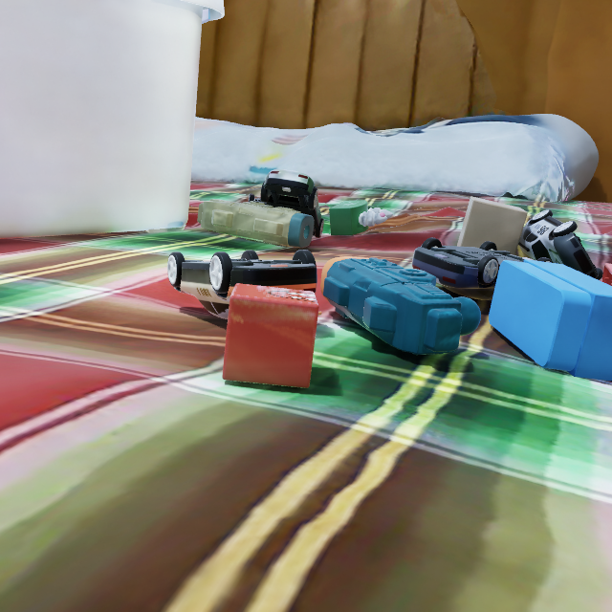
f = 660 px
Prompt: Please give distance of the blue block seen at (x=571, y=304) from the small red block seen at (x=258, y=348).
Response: Roughly 8 cm.

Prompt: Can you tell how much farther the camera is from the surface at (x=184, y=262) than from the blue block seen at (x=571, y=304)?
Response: Roughly 3 cm.

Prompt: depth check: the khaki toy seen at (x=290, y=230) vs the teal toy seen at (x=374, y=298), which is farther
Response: The khaki toy.

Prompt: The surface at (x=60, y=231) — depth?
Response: Roughly 33 cm.

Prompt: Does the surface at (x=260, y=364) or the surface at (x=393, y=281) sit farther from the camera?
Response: The surface at (x=393, y=281).

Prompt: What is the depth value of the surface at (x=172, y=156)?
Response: Roughly 36 cm.

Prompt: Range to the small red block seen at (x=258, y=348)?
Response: Roughly 13 cm.

